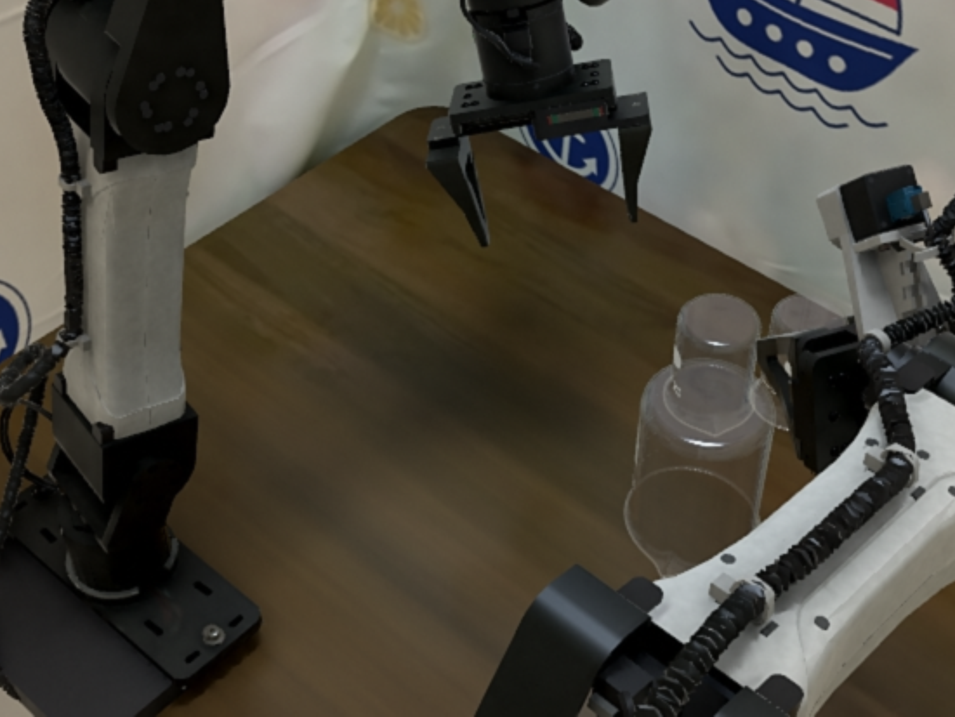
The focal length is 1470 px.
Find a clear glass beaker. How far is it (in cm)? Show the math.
Pixel: (702, 328)
Edges: (705, 434), (718, 293)
Size in pixels = sqrt((718 - 705)**2 + (434 - 293)**2) = 142 px
Actual size ~ 8.9 cm
Depth = focal length * actual size / size in pixels = 1470 * 8.9 / 142 = 92.1 cm
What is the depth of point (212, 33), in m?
0.719
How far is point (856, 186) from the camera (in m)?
0.703
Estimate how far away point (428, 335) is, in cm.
115.8
